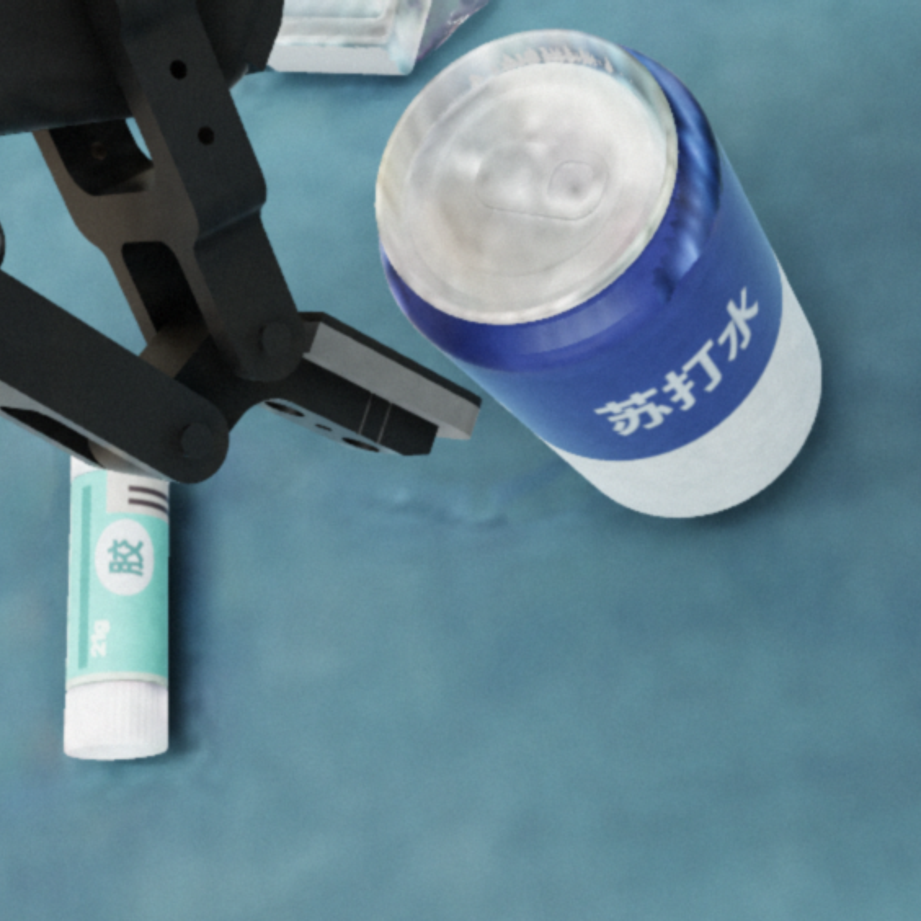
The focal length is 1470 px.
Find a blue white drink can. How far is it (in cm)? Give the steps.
Pixel: (562, 235)
Endpoints: (444, 355), (750, 205)
Size in pixels = sqrt((750 - 444)**2 + (355 - 205)**2) = 341 px
True size ~ 6.2 cm
Depth = focal length * true size / size in pixels = 1470 * 6.2 / 341 = 26.7 cm
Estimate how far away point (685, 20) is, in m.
0.388
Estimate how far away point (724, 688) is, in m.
0.333
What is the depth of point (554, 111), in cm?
25.3
